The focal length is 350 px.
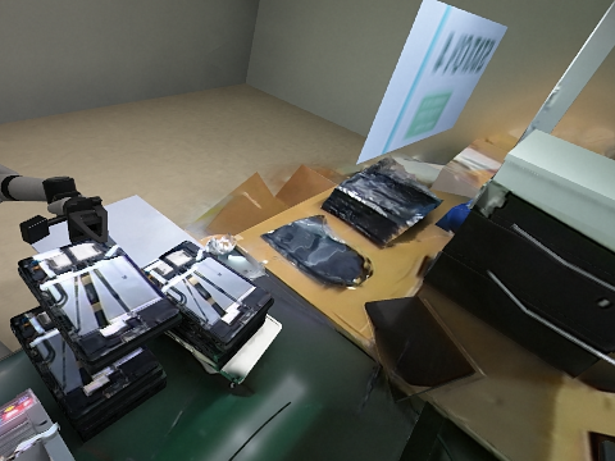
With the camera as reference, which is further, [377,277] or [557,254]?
[377,277]

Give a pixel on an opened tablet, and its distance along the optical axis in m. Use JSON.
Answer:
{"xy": [99, 329], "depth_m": 0.505}

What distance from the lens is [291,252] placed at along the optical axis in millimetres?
1040

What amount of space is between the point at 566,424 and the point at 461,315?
323mm

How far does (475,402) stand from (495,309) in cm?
30.3

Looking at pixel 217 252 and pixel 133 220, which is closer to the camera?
pixel 217 252

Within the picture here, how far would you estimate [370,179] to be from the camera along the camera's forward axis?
4.671ft

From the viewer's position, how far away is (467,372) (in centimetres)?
87.7

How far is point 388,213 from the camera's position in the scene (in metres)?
1.255

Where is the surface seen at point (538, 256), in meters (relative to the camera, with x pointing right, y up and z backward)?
(0.577, -0.067, -0.925)

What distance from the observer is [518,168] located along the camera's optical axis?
881 mm

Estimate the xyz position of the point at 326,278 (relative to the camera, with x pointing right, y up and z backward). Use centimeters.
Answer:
(4.9, -13.8, -100.4)

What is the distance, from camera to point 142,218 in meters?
1.215

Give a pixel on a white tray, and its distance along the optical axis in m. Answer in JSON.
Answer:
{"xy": [247, 359], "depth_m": 0.693}

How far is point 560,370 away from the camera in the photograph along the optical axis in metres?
0.994

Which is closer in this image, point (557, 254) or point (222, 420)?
point (222, 420)

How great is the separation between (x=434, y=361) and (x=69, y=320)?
782 mm

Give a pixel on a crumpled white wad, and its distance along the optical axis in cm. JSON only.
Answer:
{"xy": [224, 246], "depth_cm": 86.8}

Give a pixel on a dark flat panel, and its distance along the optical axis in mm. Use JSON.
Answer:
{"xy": [414, 339], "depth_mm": 909}

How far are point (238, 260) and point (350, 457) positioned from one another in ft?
1.833

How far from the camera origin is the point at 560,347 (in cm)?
97.3
